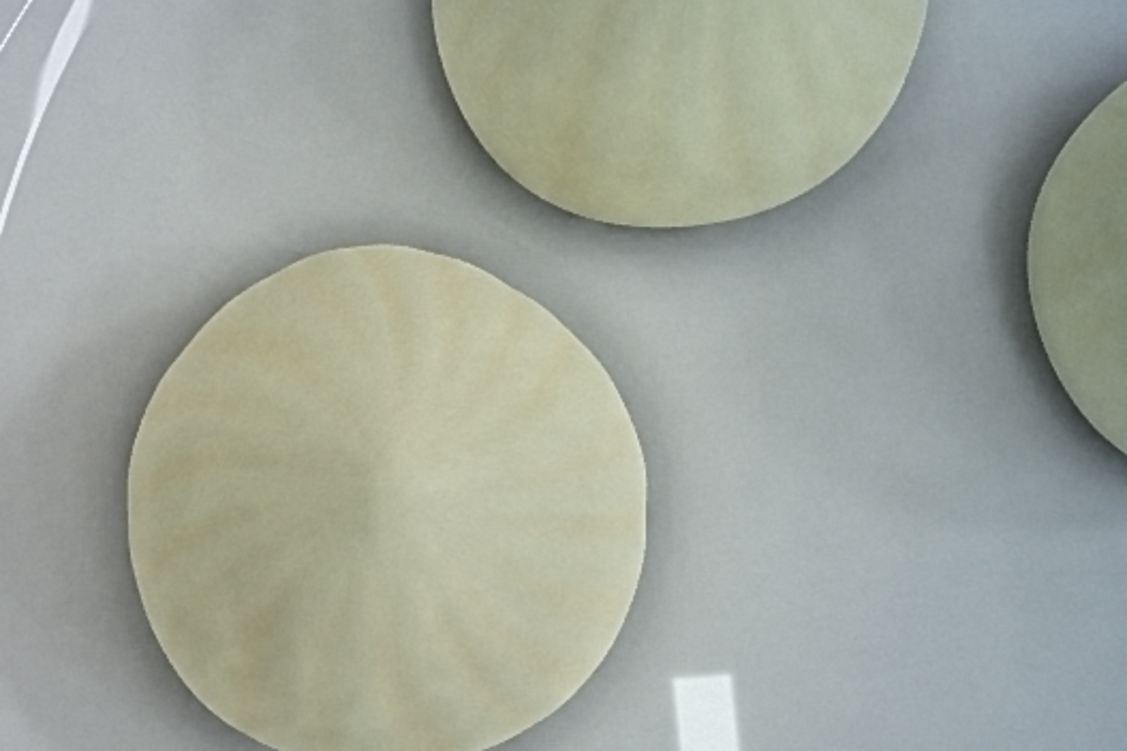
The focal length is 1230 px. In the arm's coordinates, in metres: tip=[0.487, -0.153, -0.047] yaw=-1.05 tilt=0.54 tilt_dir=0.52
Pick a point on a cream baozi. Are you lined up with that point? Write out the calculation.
Cream baozi: pixel (364, 450)
Where the gripper would land: (365, 691)
Error right in the image ≈ 0.000 m
Error up in the image ≈ 0.034 m
Image right, in the arm's axes = (cos(yaw), sin(yaw)) = (cos(-1.05), sin(-1.05)) = (0.498, -0.867)
Image up, in the arm's axes = (-sin(yaw), cos(yaw)) = (0.867, 0.498)
Move = error right × image right + error up × image up = 0.000 × (0.498, -0.867) + 0.034 × (0.867, 0.498) = (0.029, 0.017) m
Goal = tip + move = (0.487, -0.153) + (0.029, 0.017) = (0.516, -0.136) m
Distance to move = √(0.029² + 0.017²) = 0.034 m
Lined up (within 0.02 m)? 0.034 ≥ 0.02, so no
